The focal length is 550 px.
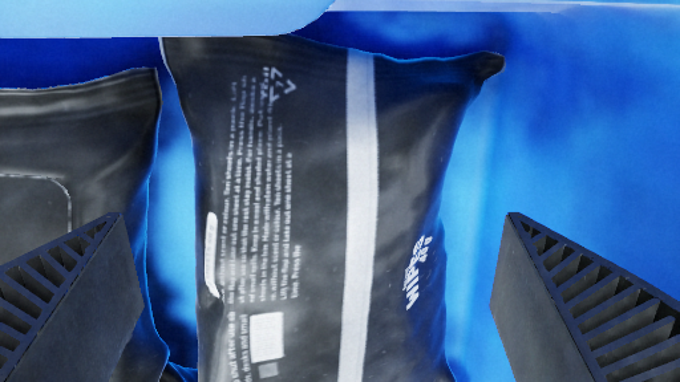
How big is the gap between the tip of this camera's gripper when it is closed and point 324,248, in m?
0.008

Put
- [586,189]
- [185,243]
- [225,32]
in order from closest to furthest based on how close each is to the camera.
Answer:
1. [225,32]
2. [586,189]
3. [185,243]

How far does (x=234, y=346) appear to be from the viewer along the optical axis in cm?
14.0

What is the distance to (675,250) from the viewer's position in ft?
0.350

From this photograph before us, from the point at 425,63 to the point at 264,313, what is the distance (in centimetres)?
7.8

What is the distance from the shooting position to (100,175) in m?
0.132

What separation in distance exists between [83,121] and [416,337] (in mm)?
111

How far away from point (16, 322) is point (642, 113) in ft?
0.396

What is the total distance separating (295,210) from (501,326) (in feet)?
0.179

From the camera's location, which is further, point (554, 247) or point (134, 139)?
point (134, 139)

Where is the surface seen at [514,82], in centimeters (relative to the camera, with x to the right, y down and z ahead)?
(4.8, -3.0, 15.0)

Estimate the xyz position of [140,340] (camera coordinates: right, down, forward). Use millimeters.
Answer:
(-58, 44, 160)

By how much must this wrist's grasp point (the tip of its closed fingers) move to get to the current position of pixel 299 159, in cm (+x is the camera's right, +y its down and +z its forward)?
(-0.4, -1.7, 0.1)

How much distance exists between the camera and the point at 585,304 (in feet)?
0.301

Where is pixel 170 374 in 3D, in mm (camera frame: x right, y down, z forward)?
(-54, 59, 174)

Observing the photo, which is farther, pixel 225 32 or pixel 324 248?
pixel 324 248

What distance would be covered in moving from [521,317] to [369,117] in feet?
0.195

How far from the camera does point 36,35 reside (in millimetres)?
76

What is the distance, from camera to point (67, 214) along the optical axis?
130 mm

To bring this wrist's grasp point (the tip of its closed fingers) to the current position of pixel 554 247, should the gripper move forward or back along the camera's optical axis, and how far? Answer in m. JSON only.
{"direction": "back", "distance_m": 0.029}

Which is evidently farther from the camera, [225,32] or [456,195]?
[456,195]

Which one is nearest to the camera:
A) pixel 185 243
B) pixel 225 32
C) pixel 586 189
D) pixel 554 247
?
pixel 225 32

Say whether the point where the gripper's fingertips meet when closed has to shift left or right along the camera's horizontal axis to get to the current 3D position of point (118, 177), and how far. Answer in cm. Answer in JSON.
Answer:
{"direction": "left", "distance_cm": 5.0}

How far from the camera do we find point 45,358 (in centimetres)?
8.5

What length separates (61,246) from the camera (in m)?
0.104

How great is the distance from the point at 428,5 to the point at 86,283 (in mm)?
81

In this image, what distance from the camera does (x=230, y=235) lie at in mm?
133
